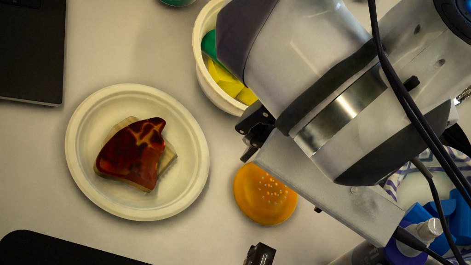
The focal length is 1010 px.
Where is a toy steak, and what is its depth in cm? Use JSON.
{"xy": [127, 151], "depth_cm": 101.8}
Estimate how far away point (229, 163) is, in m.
1.08
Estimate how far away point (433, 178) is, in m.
1.17
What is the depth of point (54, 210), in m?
0.98
